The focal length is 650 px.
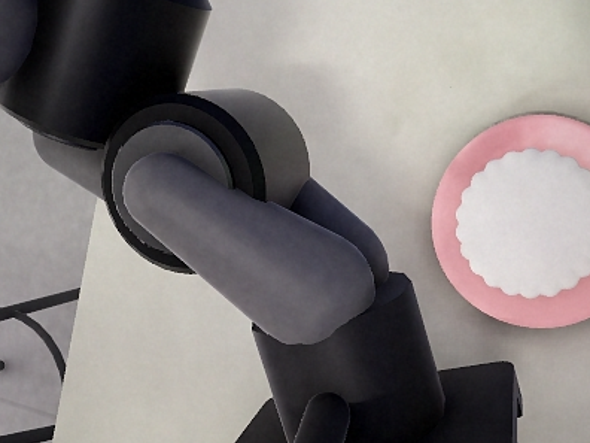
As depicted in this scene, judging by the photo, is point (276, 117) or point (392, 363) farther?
point (276, 117)

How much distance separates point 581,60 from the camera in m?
0.286

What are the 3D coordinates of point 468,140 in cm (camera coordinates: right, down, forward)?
(8.2, -3.8, 30.3)

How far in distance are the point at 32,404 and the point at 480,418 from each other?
131.7 centimetres

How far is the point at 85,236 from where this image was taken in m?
1.324

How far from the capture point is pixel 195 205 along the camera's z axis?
188mm

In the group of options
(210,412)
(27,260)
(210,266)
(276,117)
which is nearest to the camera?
(210,266)

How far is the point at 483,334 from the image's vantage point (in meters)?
0.294

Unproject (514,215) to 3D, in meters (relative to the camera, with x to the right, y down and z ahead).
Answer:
(0.091, -0.002, 0.268)

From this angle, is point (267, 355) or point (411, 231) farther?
point (411, 231)

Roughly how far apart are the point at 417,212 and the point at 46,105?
0.174m

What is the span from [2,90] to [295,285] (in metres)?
0.113

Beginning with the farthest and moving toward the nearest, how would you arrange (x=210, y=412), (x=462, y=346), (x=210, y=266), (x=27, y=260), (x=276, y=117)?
(x=27, y=260)
(x=210, y=412)
(x=462, y=346)
(x=276, y=117)
(x=210, y=266)

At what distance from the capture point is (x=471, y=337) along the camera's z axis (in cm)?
29.6

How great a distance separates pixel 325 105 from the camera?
0.333 m

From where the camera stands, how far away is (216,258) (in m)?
0.190

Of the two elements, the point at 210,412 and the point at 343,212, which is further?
the point at 210,412

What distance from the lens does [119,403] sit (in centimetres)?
36.8

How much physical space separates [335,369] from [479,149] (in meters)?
0.134

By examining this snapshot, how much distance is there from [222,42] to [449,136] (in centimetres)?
13.7

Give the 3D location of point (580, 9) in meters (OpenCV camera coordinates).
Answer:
(0.129, -0.095, 0.288)

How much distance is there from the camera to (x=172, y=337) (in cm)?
35.8

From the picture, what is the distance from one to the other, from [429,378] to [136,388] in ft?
0.672
